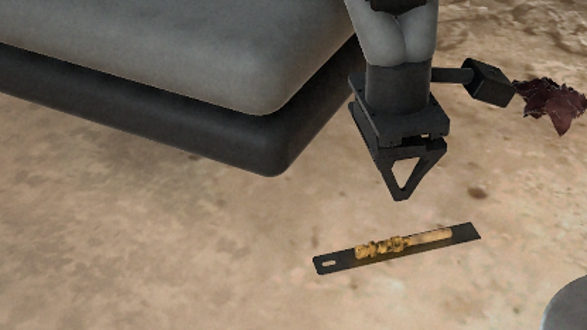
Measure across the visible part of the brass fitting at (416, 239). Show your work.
Real size: about 10.9 cm
Edge pixels: (355, 252), (450, 232)
Apparent size = sqrt((450 - 355)^2 + (252 - 232)^2) = 97 px
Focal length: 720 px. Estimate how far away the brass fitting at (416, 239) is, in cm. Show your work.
Depth = focal length * real size / apparent size = 720 * 10.9 / 97 = 80.9 cm
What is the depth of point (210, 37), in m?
0.724
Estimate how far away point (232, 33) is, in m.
0.724
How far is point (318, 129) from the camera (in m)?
0.826
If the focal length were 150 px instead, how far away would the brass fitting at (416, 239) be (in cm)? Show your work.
Depth = focal length * real size / apparent size = 150 * 10.9 / 97 = 16.9 cm
